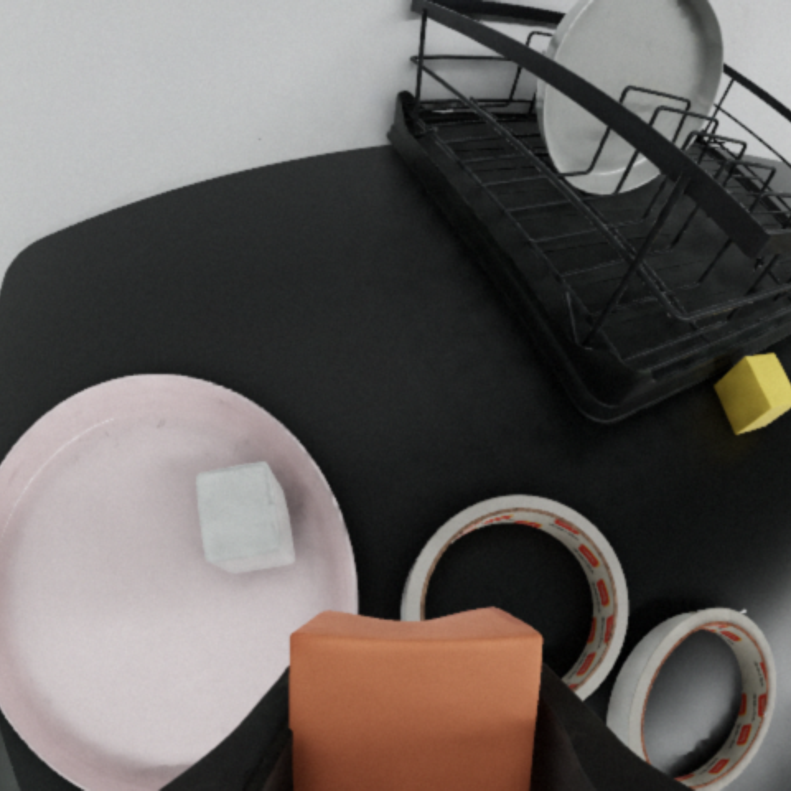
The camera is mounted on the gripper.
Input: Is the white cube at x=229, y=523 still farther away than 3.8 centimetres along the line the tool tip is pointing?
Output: yep
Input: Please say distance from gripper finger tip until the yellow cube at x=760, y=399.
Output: ~24.2 centimetres
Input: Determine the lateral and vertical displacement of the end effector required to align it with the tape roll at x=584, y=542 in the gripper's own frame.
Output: 7.2 centimetres right and 1.2 centimetres down
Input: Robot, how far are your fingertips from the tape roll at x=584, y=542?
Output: ~12.3 centimetres
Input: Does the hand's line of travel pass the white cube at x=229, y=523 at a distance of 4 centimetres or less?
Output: nope
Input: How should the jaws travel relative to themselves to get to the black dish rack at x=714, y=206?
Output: 10.3 centimetres right, 11.6 centimetres up and 6.1 centimetres forward
